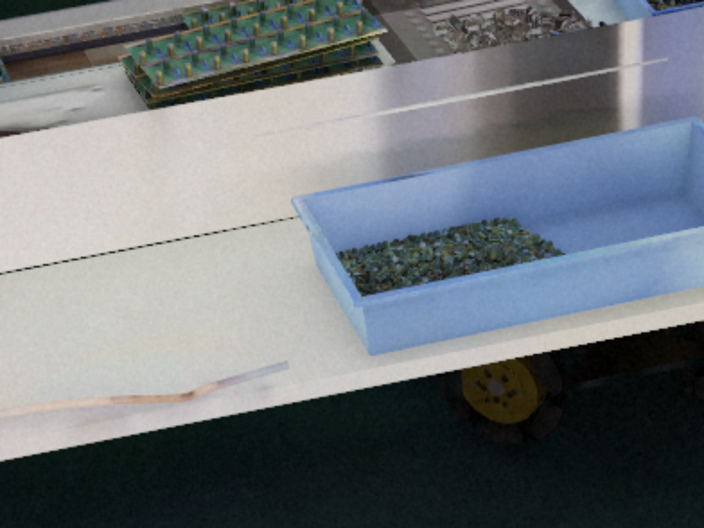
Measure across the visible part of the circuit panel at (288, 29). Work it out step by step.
Physical size ≈ 23.8 cm
Edges: (142, 66), (368, 10)
Apparent size = √((368 - 142)² + (66 - 10)²) = 233 px
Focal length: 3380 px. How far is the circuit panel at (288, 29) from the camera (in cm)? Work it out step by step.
Depth = focal length × physical size / apparent size = 3380 × 23.8 / 233 = 345.3 cm
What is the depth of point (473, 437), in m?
4.153
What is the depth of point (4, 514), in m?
4.096
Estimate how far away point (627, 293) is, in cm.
318.5
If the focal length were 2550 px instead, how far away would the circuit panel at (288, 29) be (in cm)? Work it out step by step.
Depth = focal length × physical size / apparent size = 2550 × 23.8 / 233 = 260.5 cm
